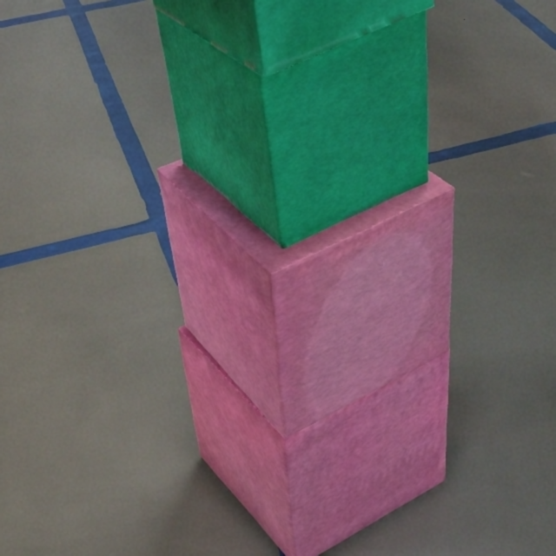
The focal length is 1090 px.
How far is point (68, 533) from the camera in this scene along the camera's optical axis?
35.2 cm

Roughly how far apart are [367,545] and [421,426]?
0.138 feet

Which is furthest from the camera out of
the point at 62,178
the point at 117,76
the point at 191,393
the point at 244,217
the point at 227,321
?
the point at 117,76

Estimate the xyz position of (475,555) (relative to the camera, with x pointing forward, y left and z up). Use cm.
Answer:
(33.5, -6.1, -8.5)

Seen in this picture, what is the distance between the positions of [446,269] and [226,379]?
72 millimetres

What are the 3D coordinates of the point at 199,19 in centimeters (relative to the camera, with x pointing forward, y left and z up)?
(25.0, 1.8, 5.9)

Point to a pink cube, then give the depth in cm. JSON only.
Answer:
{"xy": [378, 464], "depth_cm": 33.1}

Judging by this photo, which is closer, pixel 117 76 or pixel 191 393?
pixel 191 393

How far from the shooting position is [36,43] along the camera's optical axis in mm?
642

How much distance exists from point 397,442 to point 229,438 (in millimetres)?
52

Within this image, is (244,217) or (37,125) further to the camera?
(37,125)

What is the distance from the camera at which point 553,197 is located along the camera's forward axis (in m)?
0.48

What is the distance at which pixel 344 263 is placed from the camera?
274mm

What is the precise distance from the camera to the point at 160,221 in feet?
1.60

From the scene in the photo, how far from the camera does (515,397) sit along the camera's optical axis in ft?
1.27

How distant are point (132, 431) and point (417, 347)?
125mm

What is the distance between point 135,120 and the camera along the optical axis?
0.56 metres

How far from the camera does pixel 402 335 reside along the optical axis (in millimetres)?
303
